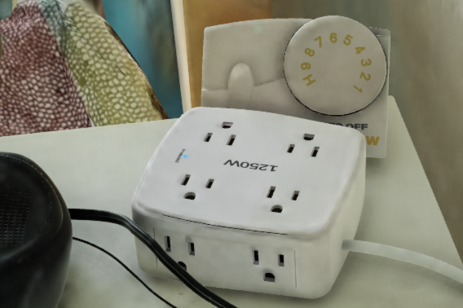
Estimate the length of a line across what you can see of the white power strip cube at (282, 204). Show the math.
True size ≈ 11.5 cm
Opposite edges: (137, 185), (361, 215)
Apparent size = √((361 - 137)² + (215 - 185)²) = 226 px
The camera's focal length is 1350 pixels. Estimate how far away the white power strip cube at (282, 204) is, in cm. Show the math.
Distance from the camera = focal length × true size / apparent size = 1350 × 11.5 / 226 = 68.7 cm
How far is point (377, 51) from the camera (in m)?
0.74
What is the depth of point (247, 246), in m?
0.66
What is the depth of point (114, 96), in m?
0.91
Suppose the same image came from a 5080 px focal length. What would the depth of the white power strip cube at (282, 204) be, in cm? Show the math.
Distance from the camera = focal length × true size / apparent size = 5080 × 11.5 / 226 = 258.5 cm
